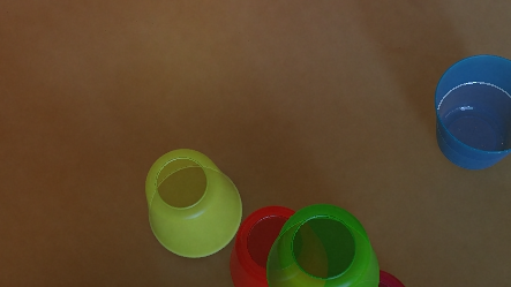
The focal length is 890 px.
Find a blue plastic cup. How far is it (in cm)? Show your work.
Position in the image: (488, 123)
Edge pixels: (489, 55), (489, 166)
Apparent size = 166 - 55 = 111 px
Physical size ≈ 8.8 cm
Depth = focal length · physical size / apparent size = 890 · 8.8 / 111 = 70.6 cm
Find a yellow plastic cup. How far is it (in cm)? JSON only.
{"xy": [204, 202], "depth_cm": 65.5}
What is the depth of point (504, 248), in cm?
69.6
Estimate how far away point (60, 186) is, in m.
0.763
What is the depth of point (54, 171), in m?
0.769
